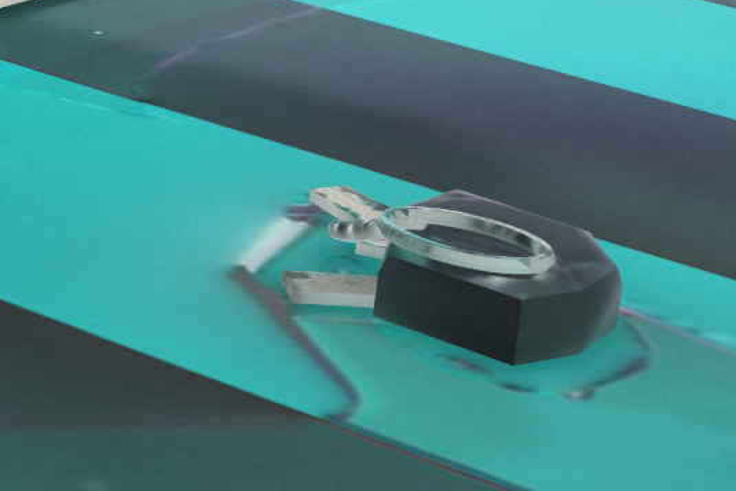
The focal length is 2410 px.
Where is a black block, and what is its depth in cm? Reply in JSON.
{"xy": [559, 307], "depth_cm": 35.6}
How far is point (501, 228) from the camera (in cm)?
36.8
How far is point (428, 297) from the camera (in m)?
0.359
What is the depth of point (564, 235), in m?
0.379
